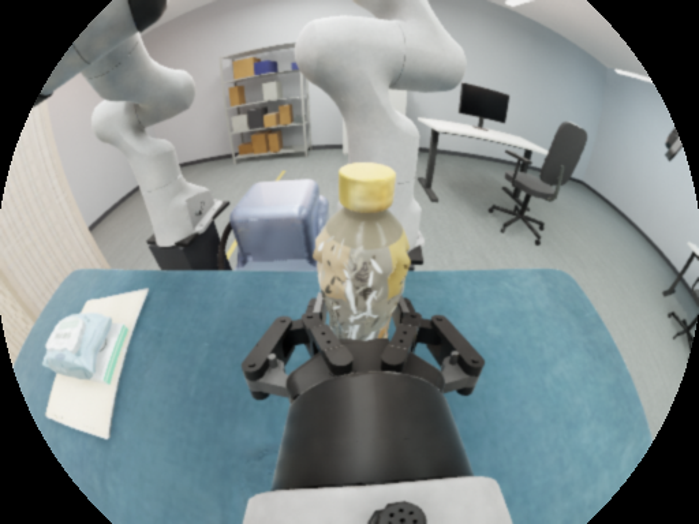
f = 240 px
Q1. I'm trying to figure out how much farther back the notepad located at x=113, y=307 is than the plastic drink bottle located at x=366, y=303. Any idea? I need it in centimetres. Leave out the unit.
A1. 16.6

Q2. Depth to the surface at x=169, y=419, please. I need it in centimetres. Leave out the unit.
A2. 19.9

Q3. Need the closer of the surface at x=423, y=309 and the surface at x=264, y=257 to the camera.
A3. surface at x=423, y=309

Q4. The notepad located at x=113, y=307 from the surface at x=447, y=299, distance? I need it in centimetres. Leave out the unit.
A4. 62.0

Q5. Could you figure out which of the surface at x=135, y=306 and the surface at x=124, y=370 is farther away?
A5. surface at x=135, y=306

